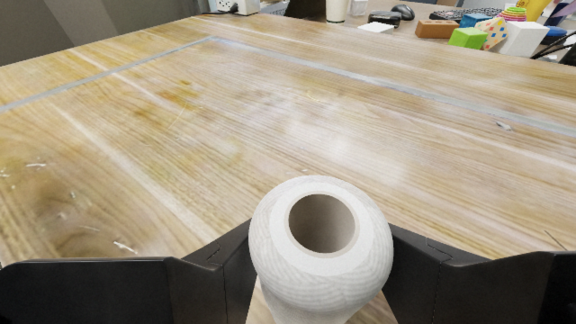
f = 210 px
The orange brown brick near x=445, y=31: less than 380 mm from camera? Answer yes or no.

No

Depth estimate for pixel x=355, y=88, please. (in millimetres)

It's 357 mm away.

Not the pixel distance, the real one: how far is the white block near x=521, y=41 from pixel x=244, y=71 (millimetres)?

Roughly 702 mm.

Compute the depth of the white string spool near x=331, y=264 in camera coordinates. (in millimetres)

Close to 61 mm.

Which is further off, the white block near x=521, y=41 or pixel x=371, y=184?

Looks like the white block near x=521, y=41.

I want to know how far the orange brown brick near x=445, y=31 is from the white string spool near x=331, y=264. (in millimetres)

My estimate is 870 mm.

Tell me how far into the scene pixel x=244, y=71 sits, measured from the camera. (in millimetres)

Its depth is about 408 mm.

